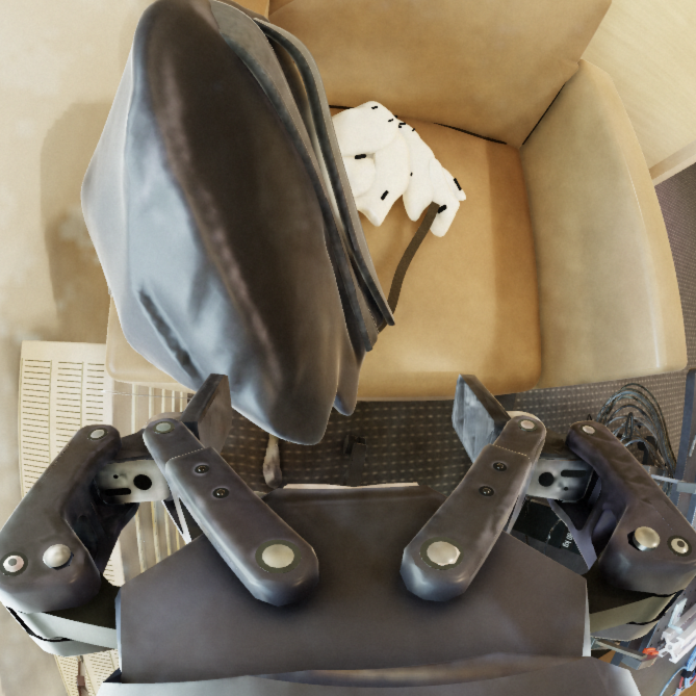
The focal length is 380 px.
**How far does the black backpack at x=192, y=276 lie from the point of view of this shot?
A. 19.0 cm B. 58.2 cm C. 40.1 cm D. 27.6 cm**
A.

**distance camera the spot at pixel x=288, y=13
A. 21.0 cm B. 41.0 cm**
B.

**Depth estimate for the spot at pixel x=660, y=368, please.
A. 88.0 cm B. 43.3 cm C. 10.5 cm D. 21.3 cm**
B.

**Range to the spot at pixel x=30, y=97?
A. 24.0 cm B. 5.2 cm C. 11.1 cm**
A.

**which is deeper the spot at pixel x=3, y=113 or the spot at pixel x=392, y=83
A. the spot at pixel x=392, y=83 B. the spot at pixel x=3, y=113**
A.

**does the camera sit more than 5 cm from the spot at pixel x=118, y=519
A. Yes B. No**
A.

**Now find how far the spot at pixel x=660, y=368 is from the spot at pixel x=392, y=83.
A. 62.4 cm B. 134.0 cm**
A.

